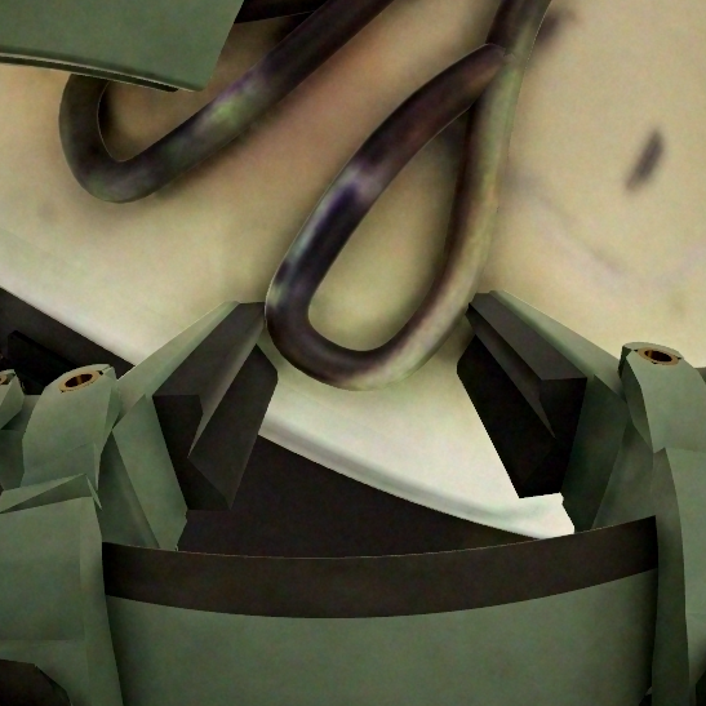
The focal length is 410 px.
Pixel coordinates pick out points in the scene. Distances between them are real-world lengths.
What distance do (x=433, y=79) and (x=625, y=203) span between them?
6.0 cm

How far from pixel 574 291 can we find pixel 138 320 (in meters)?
0.12

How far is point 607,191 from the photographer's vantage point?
0.286 feet

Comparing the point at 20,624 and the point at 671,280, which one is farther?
the point at 671,280

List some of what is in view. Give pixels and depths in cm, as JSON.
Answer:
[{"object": "scissors", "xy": [488, 81], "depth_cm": 7.0}]

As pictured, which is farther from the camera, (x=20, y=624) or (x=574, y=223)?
(x=574, y=223)

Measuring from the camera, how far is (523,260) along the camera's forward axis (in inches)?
3.77

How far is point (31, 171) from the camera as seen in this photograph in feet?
0.27

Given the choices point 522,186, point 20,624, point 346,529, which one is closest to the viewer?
point 20,624

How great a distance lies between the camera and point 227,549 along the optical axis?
4.337 ft

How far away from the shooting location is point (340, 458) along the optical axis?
0.395 ft

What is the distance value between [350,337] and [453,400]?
0.112ft

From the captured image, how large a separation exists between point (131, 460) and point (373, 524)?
4.355 feet

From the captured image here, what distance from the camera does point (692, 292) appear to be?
3.83 inches

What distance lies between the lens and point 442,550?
131.8cm

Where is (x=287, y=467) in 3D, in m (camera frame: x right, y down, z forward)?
(-0.191, 0.331, 1.156)

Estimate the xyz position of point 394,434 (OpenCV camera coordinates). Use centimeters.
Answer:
(1.2, 2.3, 11.7)

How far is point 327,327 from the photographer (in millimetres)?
103
